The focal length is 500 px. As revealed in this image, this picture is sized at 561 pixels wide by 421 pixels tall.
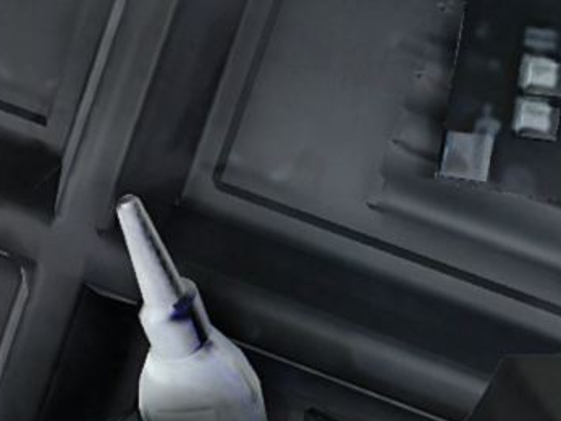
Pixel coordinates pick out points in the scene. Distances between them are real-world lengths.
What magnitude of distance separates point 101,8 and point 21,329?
4.08 inches

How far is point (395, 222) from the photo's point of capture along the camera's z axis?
0.171 m

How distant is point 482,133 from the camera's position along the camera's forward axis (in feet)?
0.525

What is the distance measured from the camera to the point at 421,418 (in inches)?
6.79

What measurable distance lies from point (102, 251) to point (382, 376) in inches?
3.27

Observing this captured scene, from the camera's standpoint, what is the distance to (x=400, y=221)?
17.1cm

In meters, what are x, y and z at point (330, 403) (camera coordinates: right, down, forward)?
(0.014, 0.062, 0.171)

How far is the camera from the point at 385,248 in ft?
0.555

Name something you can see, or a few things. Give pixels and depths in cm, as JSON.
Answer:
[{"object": "small black rectangular plate", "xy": [532, 81], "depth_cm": 15.4}]

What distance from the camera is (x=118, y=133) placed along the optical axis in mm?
133

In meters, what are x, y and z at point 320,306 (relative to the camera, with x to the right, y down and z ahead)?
(0.009, 0.025, 0.142)

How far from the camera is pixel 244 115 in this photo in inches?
6.56

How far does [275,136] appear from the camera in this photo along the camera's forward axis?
167 mm
